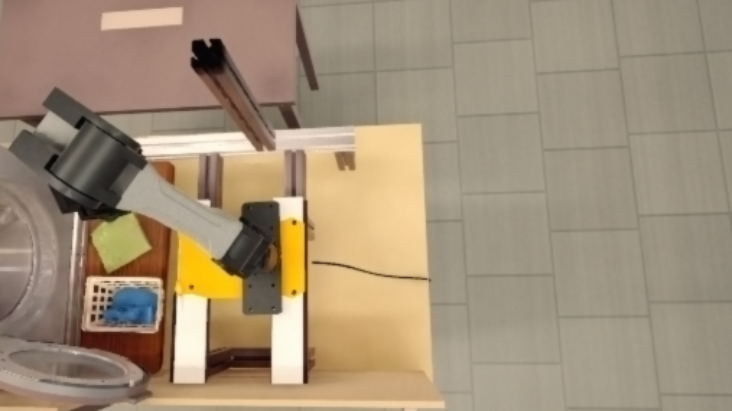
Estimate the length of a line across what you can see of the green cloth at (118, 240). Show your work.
True size: about 10.3 cm
Opposite edges: (98, 250), (142, 230)
Size in pixels = sqrt((142 - 98)^2 + (250 - 230)^2) = 48 px
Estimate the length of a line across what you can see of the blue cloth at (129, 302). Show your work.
True size: about 6.9 cm
Opposite edges: (128, 322), (131, 288)
Size in pixels = sqrt((131 - 128)^2 + (322 - 288)^2) = 34 px
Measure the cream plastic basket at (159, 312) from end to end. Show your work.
True size: about 16.0 cm
Opposite edges: (83, 303), (163, 305)
Size in pixels = sqrt((163 - 83)^2 + (305 - 303)^2) = 80 px
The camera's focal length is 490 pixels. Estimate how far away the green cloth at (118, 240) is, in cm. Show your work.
Distance from the camera = focal length * true size / size in pixels = 490 * 10.3 / 48 = 105.1 cm
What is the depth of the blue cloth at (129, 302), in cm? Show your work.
Distance from the camera = focal length * true size / size in pixels = 490 * 6.9 / 34 = 99.4 cm
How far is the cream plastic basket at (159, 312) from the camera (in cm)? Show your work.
Distance from the camera = focal length * true size / size in pixels = 490 * 16.0 / 80 = 98.0 cm
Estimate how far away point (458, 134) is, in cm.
186.3
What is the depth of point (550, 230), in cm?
176.8
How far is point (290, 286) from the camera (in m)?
0.856
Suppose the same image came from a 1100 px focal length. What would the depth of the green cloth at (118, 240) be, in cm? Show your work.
Distance from the camera = focal length * true size / size in pixels = 1100 * 10.3 / 48 = 236.0 cm
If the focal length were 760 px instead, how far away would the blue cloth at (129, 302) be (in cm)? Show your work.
Distance from the camera = focal length * true size / size in pixels = 760 * 6.9 / 34 = 154.2 cm
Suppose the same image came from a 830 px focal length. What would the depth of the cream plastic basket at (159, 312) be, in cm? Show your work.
Distance from the camera = focal length * true size / size in pixels = 830 * 16.0 / 80 = 166.0 cm
